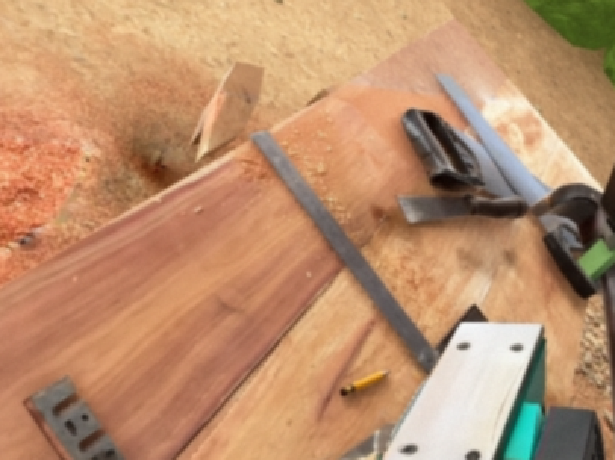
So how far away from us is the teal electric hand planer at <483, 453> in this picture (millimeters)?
433
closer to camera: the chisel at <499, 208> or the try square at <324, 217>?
try square
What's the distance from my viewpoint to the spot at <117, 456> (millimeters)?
416
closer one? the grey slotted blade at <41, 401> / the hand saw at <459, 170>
grey slotted blade
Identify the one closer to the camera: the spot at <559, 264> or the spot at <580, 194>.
spot at <580, 194>
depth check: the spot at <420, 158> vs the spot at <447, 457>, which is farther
spot at <420, 158>
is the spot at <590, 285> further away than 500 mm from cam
Yes.
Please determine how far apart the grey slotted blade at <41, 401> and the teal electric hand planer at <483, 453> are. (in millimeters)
280
